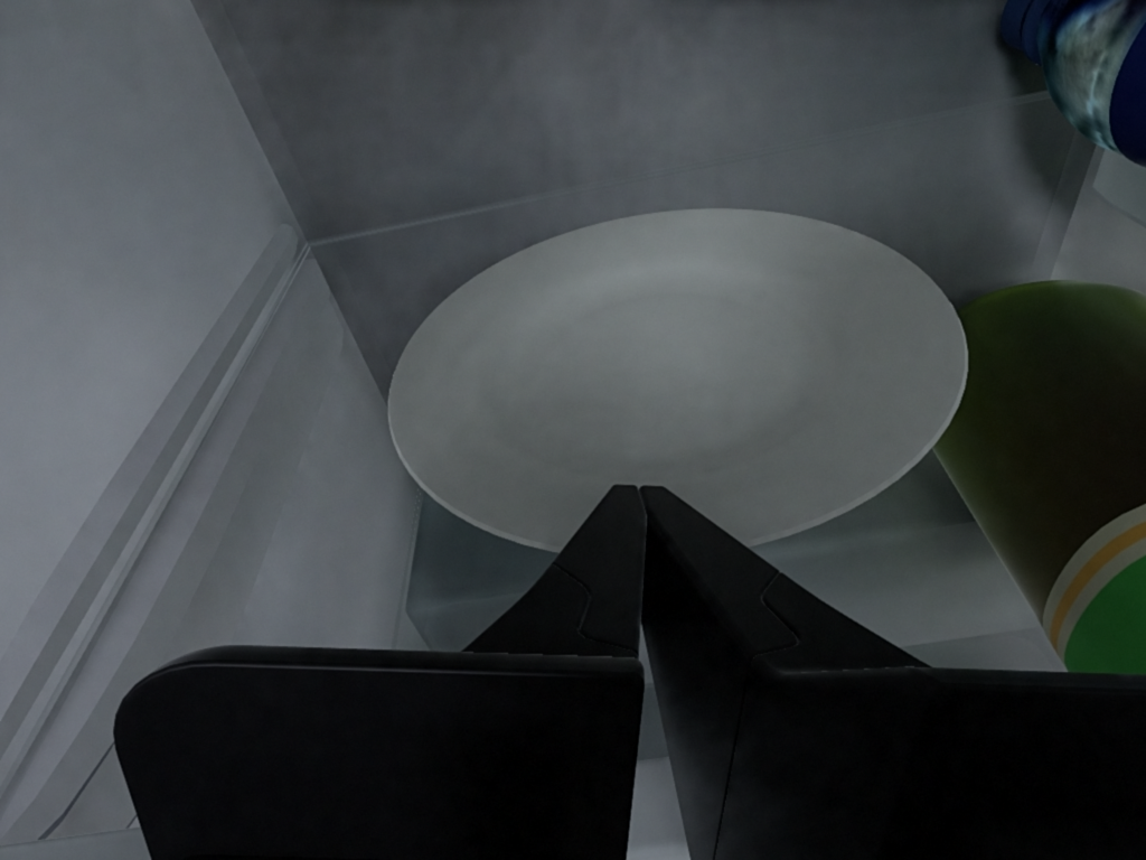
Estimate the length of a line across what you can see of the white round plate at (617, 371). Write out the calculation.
Actual size ≈ 15.0 cm
Edges: (390, 387), (967, 370)
Size in pixels = √((967 - 390)² + (387 - 370)²) = 577 px
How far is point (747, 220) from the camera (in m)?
0.227
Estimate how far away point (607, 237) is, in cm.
23.8
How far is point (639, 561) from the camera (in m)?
0.076
